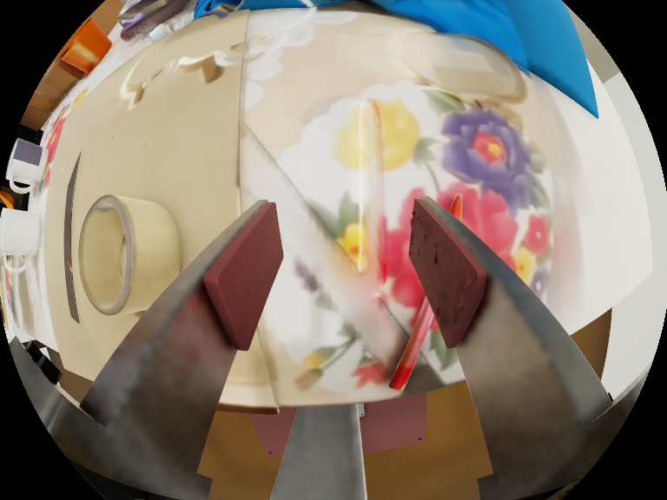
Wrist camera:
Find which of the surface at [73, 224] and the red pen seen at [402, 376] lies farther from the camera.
the surface at [73, 224]
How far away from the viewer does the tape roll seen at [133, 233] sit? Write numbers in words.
eleven centimetres
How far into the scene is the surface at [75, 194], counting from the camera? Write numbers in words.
seventeen centimetres
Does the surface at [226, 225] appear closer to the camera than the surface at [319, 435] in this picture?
yes
